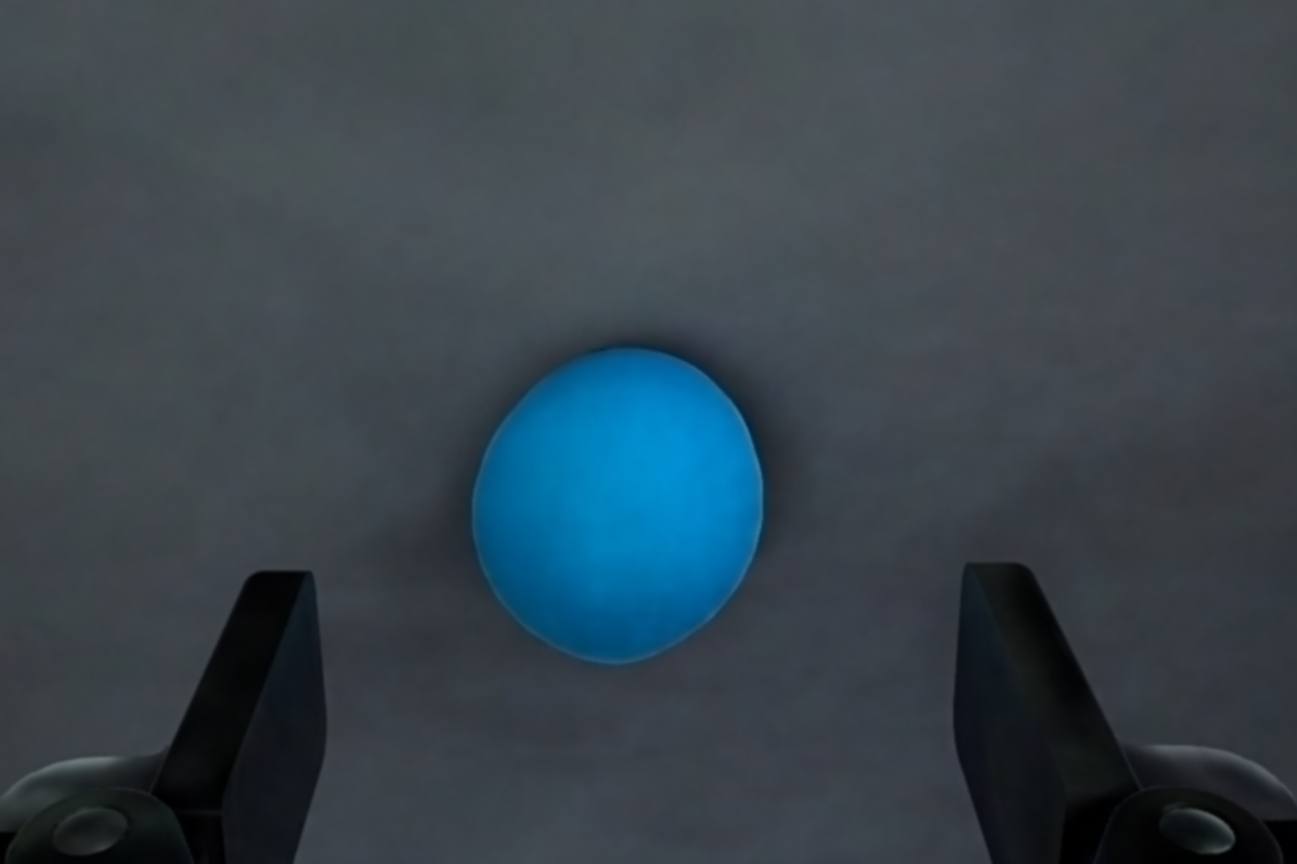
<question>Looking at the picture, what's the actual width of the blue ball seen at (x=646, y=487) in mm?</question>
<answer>Approximately 34 mm</answer>
